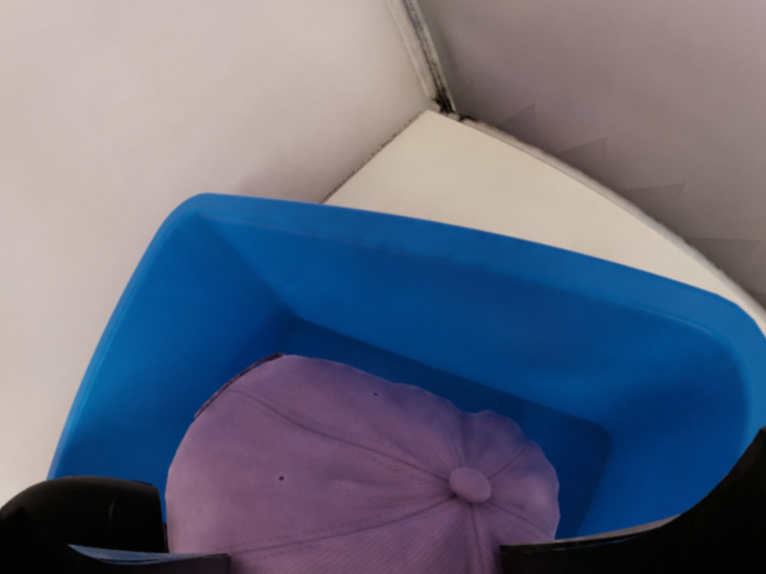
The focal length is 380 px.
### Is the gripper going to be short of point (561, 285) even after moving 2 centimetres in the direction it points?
yes

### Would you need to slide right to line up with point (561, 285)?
yes

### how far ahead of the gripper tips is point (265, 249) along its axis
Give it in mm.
~134 millimetres

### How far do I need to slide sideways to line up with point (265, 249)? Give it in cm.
left 4.7 centimetres

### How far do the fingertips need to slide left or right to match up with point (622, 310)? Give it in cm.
right 7.9 centimetres

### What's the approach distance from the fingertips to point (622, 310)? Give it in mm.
~19 millimetres

